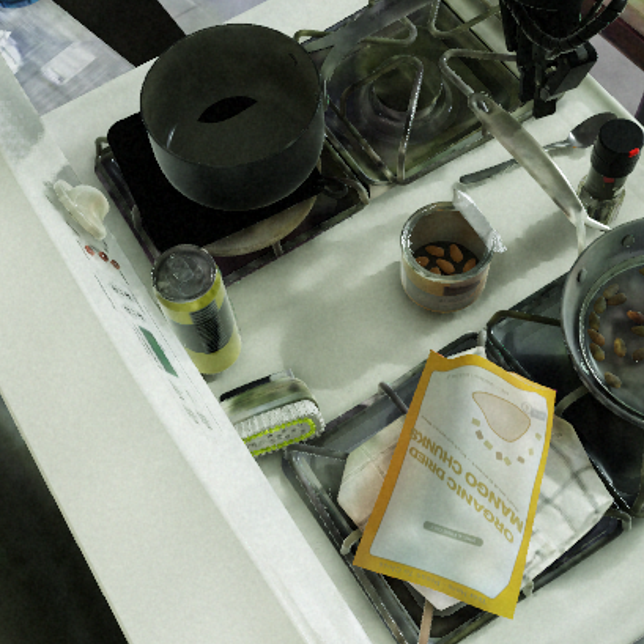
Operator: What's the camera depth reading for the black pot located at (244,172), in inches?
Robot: 31.9 inches
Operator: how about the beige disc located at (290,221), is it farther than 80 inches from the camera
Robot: no
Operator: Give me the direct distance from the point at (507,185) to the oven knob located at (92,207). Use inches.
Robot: 17.3 inches
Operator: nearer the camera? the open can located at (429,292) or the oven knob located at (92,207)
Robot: the oven knob
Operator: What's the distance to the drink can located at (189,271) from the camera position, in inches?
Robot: 29.4 inches
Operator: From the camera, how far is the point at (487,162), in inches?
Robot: 37.6 inches
